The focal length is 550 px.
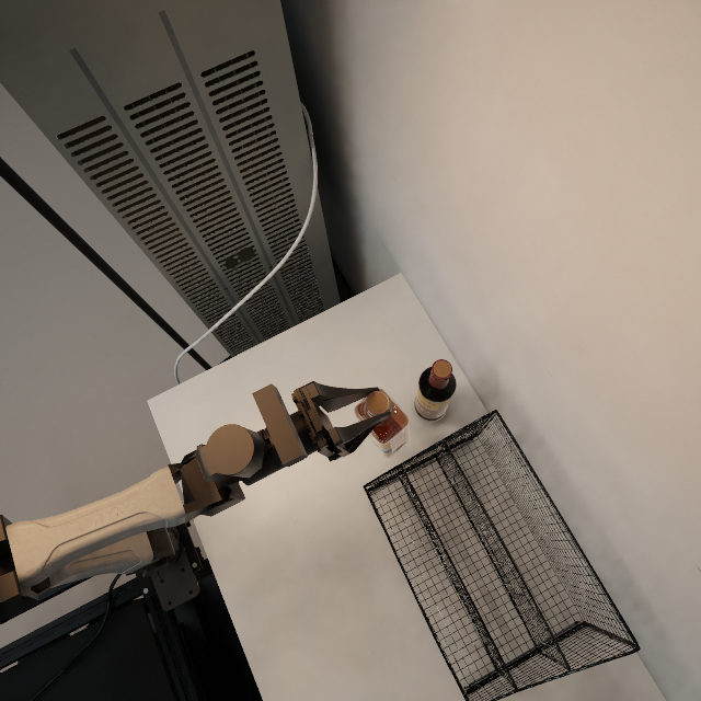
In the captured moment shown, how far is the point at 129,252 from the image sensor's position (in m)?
2.104

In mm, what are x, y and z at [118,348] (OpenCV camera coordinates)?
(-830, -6, 1976)

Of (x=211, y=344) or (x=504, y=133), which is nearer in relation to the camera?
(x=504, y=133)

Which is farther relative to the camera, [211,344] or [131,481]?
[211,344]

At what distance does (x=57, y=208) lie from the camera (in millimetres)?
2192

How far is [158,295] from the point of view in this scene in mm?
2036

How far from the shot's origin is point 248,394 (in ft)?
3.624

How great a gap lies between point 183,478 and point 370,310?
22.88 inches

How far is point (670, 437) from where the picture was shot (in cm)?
53.0

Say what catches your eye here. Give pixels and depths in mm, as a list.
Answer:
- dark brown seasoning bottle [436,392]: 899 mm
- black wire rack [566,629]: 929 mm

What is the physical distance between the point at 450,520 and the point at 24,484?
152.3 cm

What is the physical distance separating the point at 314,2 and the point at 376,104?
210mm

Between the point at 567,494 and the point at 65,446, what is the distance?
5.422 feet

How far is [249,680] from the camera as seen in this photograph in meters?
1.431

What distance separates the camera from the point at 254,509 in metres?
1.030

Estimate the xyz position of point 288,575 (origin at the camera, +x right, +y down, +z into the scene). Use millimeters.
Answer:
(-111, 404, 989)

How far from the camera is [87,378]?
6.385ft

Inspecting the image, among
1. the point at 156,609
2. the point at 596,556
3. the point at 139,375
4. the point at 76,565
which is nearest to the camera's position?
the point at 76,565
